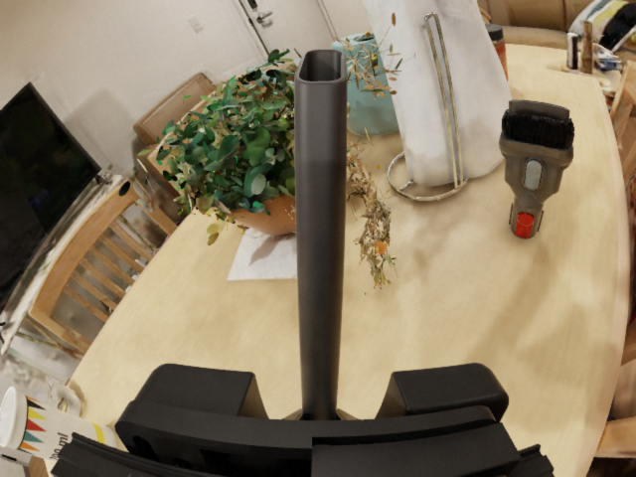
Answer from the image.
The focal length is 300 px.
closer to camera: the green plant located at (240,190) or the wire towel holder located at (389,178)? the green plant
Point (600,153) farther than the crevice nozzle located at (321,349) by? Give it in millimeters. about 197 mm
How far apart, point to point, are the green plant located at (240,190) and the wire towel holder located at (389,178)? Give it in millimeters. about 222 mm
Can you tell how far point (97,120) is from the camera? Give it in millimeters. about 1338 mm
does point (38,282) exceed 470 mm in distance from the camera yes
Report the point-to-point distance between the crevice nozzle located at (321,349) and point (97,120). Give it in millimeters. about 1922 mm
What's nearer the camera in this picture, point (629,251) or point (162,256)? point (629,251)
